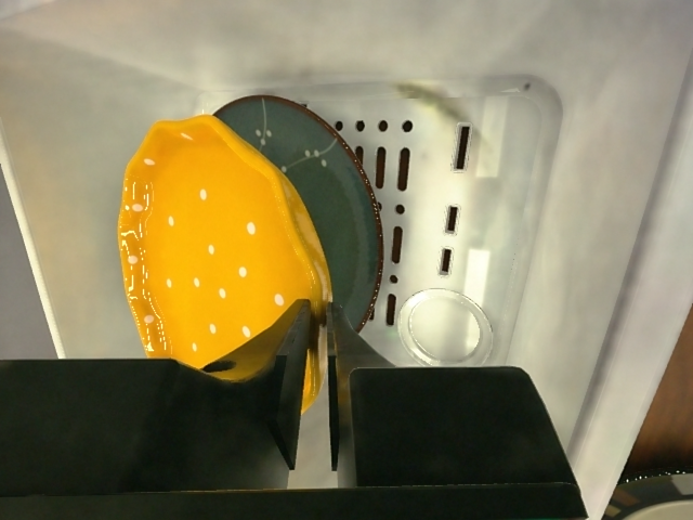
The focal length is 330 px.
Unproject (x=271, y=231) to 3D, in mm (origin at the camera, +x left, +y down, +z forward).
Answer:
(38, -15, 166)

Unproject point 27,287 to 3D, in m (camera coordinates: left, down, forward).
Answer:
(0.300, 0.026, 0.307)

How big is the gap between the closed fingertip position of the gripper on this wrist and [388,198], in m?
0.13

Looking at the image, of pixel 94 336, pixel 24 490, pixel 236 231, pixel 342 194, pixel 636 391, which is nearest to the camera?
pixel 24 490

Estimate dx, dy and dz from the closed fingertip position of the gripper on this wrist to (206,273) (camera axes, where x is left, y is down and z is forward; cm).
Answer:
(7.7, -0.8, 6.4)

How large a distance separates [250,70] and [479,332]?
25.2 centimetres

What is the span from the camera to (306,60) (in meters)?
0.20

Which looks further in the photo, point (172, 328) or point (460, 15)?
point (172, 328)

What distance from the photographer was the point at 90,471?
0.03m

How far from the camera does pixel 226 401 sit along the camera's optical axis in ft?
0.17

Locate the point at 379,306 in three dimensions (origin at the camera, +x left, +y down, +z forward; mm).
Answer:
(-28, 39, 279)

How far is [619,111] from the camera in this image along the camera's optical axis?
3.81 inches

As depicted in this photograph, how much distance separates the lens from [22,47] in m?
0.20

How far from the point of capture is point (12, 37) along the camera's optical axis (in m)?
0.19

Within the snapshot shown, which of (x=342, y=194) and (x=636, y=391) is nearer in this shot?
(x=636, y=391)

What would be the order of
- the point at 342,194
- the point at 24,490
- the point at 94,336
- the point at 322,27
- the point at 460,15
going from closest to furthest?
the point at 24,490 < the point at 460,15 < the point at 322,27 < the point at 342,194 < the point at 94,336

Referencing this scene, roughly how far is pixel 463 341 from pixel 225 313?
0.18 m

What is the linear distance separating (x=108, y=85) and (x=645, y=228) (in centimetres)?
32.5

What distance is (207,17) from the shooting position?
15.3cm

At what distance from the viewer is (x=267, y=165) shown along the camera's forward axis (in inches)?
5.47

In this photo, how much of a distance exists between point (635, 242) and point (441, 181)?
0.16 metres

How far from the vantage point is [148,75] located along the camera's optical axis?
254 millimetres

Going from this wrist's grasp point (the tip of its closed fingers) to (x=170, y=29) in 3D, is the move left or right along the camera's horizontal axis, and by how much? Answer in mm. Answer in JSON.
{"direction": "left", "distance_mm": 79}

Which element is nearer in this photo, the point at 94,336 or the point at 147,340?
the point at 147,340

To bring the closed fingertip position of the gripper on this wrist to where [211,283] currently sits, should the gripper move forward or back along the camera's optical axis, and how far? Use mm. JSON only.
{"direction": "forward", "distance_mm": 62}

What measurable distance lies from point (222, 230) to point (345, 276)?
9.6 centimetres
